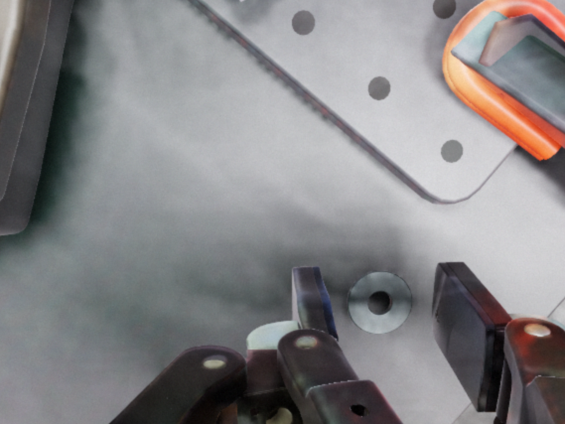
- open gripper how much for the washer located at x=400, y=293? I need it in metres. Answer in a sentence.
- For the washer located at x=400, y=293, the width is 0.019 metres.
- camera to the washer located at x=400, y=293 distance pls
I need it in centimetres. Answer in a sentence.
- Seen from the camera, the washer located at x=400, y=293 lies at a depth of 19.1 centimetres.
